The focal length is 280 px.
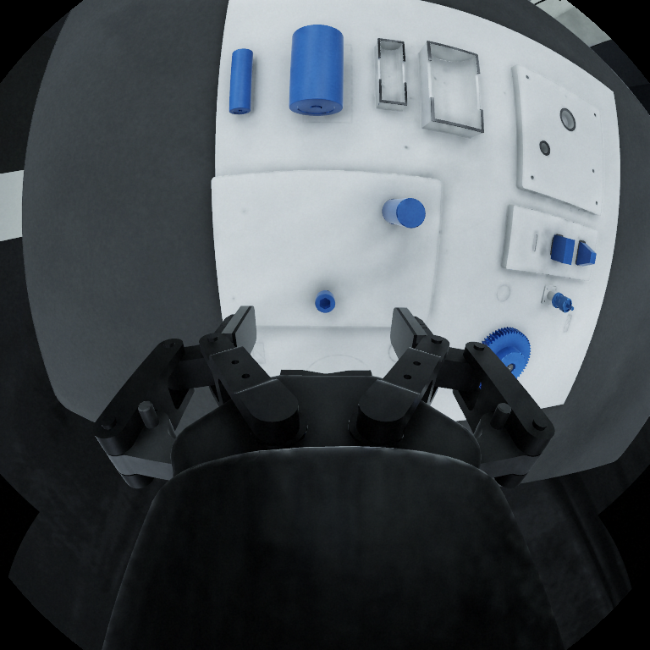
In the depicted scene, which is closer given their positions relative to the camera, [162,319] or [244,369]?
[244,369]

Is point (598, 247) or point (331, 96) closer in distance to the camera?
point (331, 96)

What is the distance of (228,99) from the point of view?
14.1 centimetres

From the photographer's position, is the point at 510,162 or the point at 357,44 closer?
the point at 357,44

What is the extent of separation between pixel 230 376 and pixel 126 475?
0.158 feet

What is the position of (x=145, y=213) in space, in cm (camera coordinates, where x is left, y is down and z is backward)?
(14.4, -8.9, -18.0)

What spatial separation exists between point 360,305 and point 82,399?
374 mm

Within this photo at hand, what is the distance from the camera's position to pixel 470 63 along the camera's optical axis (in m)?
0.12

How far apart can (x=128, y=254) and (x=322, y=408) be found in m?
0.22

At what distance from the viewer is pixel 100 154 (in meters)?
0.15

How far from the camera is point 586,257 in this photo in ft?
0.53

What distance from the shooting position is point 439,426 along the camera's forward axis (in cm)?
6.8

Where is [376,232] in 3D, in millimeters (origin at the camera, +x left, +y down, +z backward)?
(-33, -59, -170)

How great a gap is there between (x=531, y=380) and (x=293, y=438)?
0.942 ft

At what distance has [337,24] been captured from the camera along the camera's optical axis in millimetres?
115

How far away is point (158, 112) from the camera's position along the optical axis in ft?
0.48

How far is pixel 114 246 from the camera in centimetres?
18.9

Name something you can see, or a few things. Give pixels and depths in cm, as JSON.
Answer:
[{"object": "blue short cylinder", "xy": [399, 209], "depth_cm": 13.0}, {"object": "large blue cylinder", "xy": [318, 60], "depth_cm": 10.8}, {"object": "thin long blue cylinder", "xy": [241, 56], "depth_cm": 11.7}, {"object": "blue angular block", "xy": [560, 245], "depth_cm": 16.1}]
